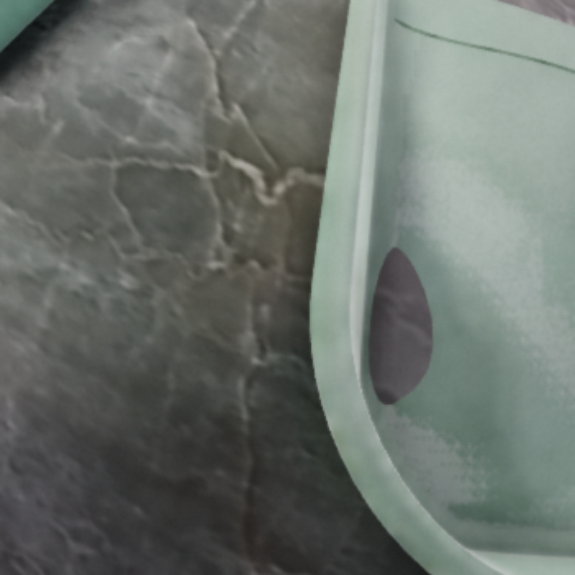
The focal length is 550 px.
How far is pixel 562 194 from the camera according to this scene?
0.317 ft

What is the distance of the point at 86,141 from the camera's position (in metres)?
0.10

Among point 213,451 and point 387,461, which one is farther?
point 213,451

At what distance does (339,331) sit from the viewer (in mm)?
62

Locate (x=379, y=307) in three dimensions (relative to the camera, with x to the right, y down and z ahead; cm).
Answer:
(1.5, 0.3, 9.2)

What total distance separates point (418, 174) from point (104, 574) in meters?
0.09

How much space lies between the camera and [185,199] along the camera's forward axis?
97 mm

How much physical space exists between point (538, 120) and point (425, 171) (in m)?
0.03

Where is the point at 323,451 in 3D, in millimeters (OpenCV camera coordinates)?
(6, 26, 85)

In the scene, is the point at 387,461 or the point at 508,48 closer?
the point at 387,461

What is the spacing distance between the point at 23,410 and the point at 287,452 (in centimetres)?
4.6

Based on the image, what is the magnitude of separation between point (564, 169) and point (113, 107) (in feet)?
0.29

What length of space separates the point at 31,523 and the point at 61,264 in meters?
0.04

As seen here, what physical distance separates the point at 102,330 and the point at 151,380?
12 millimetres

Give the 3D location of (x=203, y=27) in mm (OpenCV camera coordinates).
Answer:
(-18, -55, 108)

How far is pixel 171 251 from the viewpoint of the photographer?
3.71 inches

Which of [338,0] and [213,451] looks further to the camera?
[338,0]

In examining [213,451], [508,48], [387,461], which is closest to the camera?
[387,461]

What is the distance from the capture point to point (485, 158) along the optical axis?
0.10 meters

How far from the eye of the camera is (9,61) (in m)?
0.11

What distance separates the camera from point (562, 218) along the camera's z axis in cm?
9.5

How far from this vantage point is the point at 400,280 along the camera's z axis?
0.09 meters

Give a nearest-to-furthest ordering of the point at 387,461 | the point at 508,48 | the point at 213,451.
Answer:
the point at 387,461, the point at 213,451, the point at 508,48
